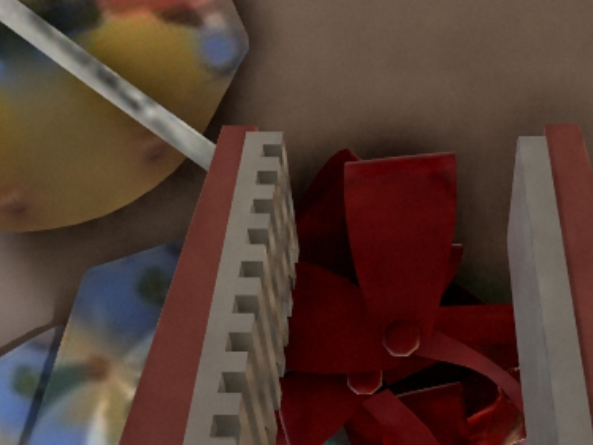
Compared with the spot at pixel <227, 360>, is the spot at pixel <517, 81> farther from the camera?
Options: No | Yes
Yes
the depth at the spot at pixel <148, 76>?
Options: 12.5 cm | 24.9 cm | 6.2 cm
12.5 cm
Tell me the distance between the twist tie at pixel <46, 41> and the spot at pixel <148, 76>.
1.4 cm
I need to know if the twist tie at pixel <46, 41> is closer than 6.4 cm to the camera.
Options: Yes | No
No
